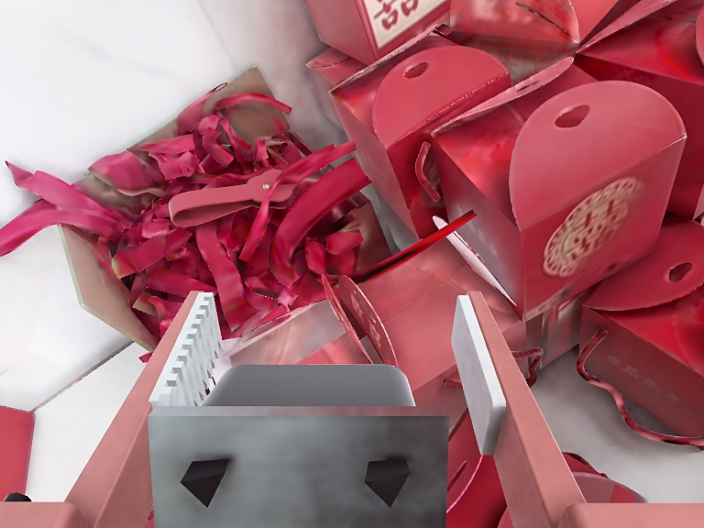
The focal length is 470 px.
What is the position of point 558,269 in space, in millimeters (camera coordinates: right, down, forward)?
(113, 3, 258)

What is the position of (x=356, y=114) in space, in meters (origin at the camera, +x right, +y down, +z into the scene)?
(0.003, -0.099, 0.314)

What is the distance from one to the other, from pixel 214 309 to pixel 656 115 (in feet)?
0.689

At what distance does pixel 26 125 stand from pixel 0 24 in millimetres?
70

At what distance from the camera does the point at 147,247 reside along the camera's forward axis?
0.354 m

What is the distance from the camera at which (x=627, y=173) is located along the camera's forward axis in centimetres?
22.0

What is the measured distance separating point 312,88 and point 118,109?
0.574ft

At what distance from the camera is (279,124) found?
45.4cm

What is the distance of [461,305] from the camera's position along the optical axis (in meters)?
0.132

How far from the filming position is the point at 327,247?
35.6 centimetres

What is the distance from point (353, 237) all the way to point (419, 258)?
54 mm

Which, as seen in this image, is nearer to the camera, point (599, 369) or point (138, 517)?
point (138, 517)

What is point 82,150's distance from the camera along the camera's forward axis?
1.275 feet

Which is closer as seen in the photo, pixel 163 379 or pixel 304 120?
pixel 163 379

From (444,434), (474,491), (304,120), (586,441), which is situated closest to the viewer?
(444,434)

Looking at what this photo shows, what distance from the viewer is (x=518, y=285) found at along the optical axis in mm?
260

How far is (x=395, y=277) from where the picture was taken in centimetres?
33.6
